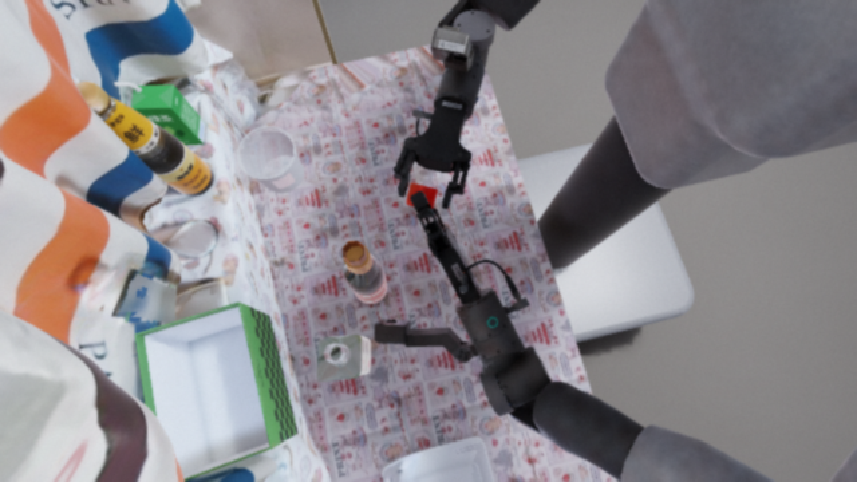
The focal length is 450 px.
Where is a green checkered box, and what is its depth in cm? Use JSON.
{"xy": [212, 396], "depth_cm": 64.4}
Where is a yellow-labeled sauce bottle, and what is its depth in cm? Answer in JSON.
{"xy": [138, 131], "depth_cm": 55.3}
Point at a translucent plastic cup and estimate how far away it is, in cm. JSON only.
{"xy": [265, 147], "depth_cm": 87.4}
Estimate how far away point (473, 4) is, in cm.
66.3
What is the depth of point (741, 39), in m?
0.31
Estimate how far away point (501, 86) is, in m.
1.50
